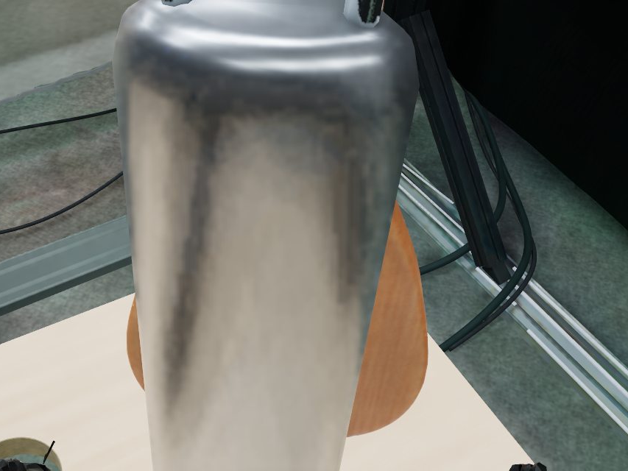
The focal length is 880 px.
Which is nearer in depth, the surface at [595, 414] or the surface at [400, 163]? Reply in plain English. -> The surface at [400, 163], by the look of it.
The surface at [509, 402] or the surface at [7, 148]: which one is farther away from the camera? Reply in plain English. -> The surface at [7, 148] is farther.
Find the depth of the surface at [71, 157]. Reply in plain English. -> Depth: 1.49 m.
